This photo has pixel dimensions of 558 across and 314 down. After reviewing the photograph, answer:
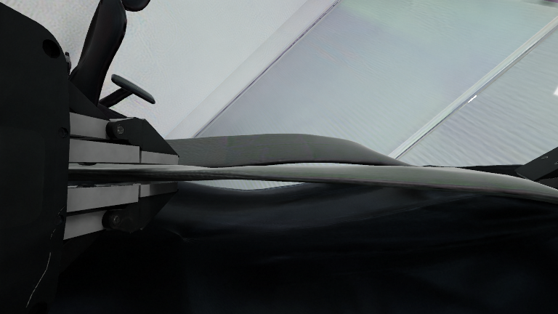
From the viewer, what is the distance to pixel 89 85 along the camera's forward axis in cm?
86.7

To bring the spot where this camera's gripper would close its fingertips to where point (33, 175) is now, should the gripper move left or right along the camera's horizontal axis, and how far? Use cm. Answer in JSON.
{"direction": "right", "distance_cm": 1.7}

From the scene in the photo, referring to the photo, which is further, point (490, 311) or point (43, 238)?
point (490, 311)

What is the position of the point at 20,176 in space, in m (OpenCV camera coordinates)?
(-0.061, 0.005, 0.059)

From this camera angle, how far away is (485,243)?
0.363 ft

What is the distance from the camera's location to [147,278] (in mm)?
140

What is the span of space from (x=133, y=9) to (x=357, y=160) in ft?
3.031

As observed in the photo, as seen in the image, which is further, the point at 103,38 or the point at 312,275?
the point at 103,38

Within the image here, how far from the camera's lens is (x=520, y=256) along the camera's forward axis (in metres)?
0.099

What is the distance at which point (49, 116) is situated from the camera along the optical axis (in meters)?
0.065

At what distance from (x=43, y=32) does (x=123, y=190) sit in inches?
2.65

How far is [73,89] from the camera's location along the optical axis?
93 mm

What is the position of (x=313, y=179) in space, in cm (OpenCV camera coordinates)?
(1.5, 1.0, 11.0)

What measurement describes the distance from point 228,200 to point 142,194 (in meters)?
0.158

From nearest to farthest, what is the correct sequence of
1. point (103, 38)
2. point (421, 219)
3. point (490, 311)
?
point (490, 311) < point (421, 219) < point (103, 38)

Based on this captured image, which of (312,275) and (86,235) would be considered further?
(312,275)

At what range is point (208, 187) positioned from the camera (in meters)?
0.333

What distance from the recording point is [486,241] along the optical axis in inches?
4.39

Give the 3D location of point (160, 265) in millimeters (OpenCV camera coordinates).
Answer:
(-72, 66, 151)

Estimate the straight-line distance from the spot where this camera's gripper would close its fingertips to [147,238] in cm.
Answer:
5.2

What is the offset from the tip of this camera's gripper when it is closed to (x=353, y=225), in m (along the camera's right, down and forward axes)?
(0.128, 0.035, 0.005)

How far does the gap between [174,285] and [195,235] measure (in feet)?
0.169

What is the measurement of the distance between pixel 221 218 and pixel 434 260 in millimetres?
163

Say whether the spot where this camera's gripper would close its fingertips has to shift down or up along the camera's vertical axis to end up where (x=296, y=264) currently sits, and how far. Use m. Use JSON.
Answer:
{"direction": "down", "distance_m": 0.048}

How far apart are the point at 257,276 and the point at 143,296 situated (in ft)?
0.195

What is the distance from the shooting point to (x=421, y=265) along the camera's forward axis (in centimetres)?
11.2

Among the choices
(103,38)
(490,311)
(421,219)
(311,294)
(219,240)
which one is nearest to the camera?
(490,311)
